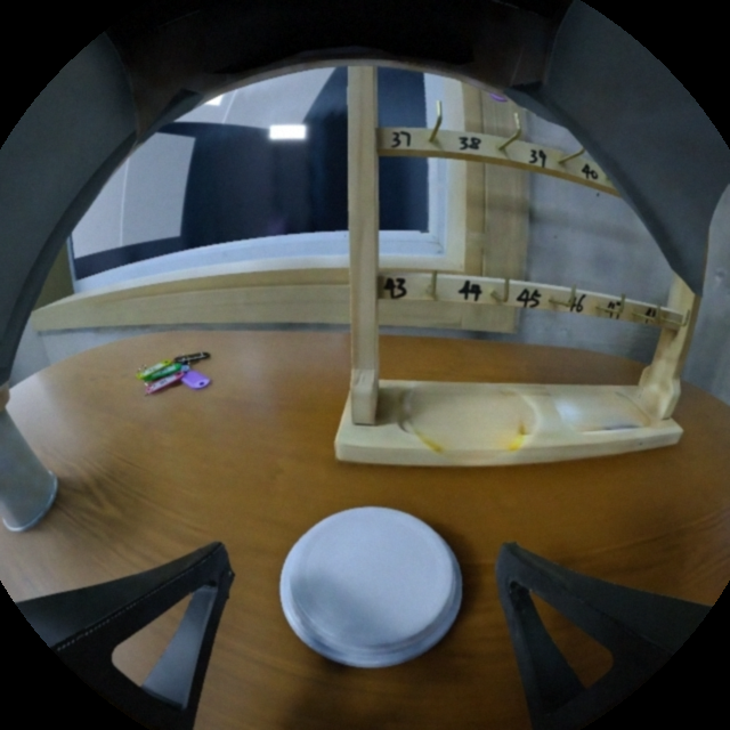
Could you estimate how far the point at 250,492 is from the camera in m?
0.15

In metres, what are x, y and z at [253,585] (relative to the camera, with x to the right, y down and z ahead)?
(-0.051, 0.101, 0.100)

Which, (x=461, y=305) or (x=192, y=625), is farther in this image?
(x=461, y=305)

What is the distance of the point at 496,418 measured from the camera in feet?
0.62

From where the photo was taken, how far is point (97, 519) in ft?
0.36

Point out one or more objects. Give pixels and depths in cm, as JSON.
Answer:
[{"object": "white lid", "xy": [392, 575], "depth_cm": 9.4}, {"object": "wooden key rack", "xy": [415, 439], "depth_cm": 17.4}]

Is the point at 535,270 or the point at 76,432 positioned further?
the point at 535,270

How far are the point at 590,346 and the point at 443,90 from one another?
1.761ft

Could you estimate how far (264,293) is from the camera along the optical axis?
0.39 m

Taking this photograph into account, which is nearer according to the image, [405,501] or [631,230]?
[405,501]

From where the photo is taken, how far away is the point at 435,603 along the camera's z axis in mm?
81

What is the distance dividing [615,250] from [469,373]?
30.2cm

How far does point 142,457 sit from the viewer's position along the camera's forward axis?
168 mm

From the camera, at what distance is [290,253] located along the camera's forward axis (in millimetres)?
573

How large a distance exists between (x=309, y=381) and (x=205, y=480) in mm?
142

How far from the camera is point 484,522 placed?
132mm

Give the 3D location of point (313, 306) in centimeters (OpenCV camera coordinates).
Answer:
(-7.1, -8.0, 38.9)

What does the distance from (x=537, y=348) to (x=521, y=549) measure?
1.132 ft
